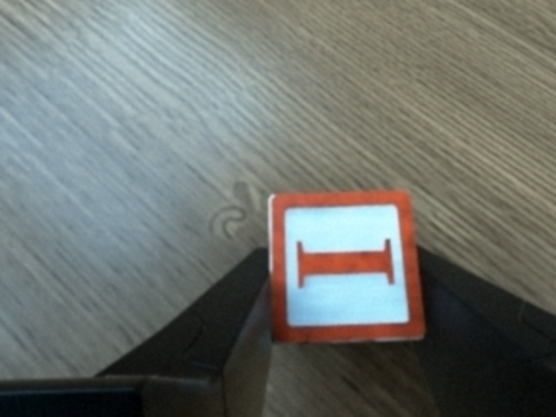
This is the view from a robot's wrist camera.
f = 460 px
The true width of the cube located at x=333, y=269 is 1.1 in.
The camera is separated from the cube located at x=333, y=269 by 3.6 in.
